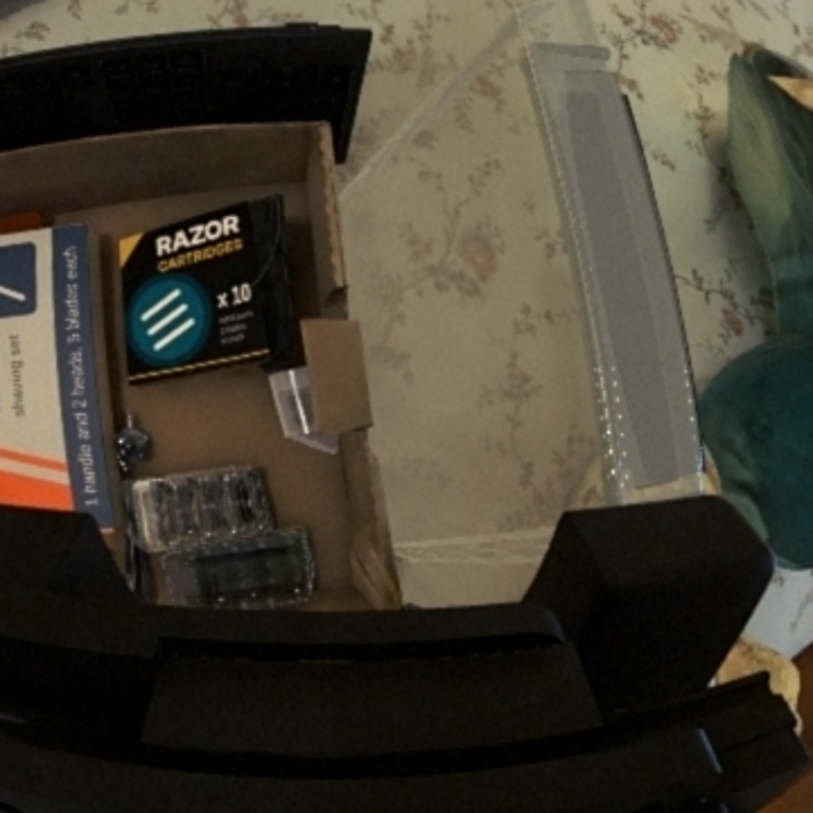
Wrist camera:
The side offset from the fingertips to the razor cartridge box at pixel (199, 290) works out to 8.1 cm left.
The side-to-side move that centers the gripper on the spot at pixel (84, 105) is 14.4 cm left.
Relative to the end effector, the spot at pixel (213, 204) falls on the left.
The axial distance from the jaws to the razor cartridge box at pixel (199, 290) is 21.9 cm.
